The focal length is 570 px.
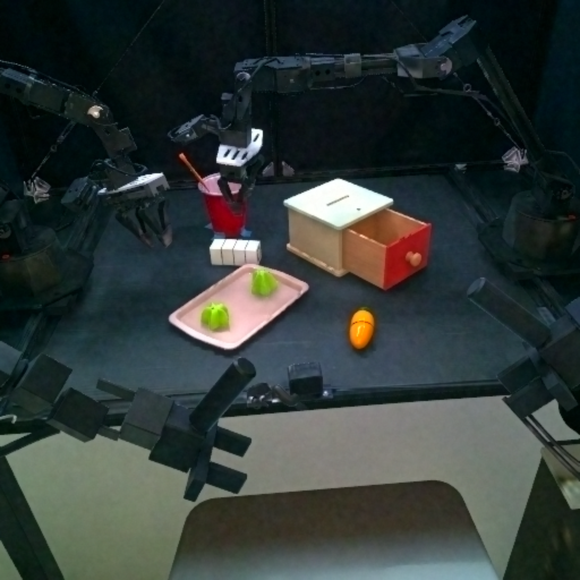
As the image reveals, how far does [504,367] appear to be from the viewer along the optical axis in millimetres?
828

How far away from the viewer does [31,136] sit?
132.2 centimetres

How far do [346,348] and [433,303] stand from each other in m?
0.193

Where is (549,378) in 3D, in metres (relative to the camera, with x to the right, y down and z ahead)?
(0.229, 0.078, 0.499)

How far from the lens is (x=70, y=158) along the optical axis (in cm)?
135.7

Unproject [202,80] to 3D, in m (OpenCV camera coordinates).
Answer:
(-0.198, -0.471, 1.279)

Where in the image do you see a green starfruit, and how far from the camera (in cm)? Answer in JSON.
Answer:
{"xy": [262, 282], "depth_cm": 98.4}

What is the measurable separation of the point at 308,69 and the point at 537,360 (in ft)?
1.839

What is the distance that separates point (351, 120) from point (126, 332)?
757 mm

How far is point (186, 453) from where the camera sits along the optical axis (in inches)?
20.79

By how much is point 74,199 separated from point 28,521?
65.6 centimetres

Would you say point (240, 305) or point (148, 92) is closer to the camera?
point (240, 305)

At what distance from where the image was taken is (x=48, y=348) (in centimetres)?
90.6

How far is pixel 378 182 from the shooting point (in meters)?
1.386

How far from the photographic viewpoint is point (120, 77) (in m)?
1.263

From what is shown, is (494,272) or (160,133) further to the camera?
(160,133)

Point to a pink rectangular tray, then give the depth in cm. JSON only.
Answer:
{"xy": [255, 317], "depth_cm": 94.7}

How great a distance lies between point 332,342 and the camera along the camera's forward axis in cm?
89.0
